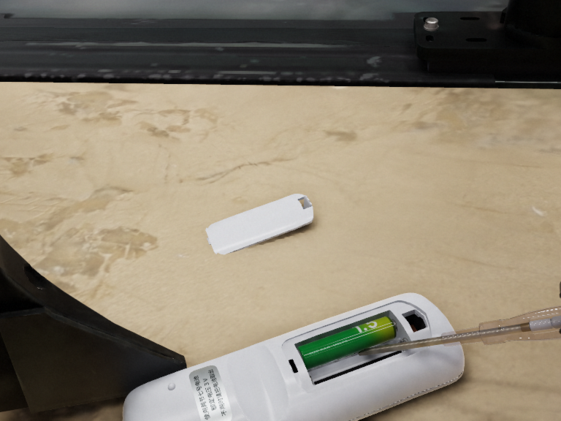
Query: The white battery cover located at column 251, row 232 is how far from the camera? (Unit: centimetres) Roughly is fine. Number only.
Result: 32
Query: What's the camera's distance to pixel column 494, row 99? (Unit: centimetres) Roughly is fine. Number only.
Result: 42
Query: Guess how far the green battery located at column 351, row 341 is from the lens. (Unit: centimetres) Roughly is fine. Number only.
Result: 24
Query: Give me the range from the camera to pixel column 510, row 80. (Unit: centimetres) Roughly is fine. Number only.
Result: 43
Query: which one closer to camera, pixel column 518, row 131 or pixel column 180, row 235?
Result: pixel column 180, row 235
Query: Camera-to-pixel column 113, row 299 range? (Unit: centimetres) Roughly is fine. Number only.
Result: 29
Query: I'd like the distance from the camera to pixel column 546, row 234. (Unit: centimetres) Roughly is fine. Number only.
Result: 31
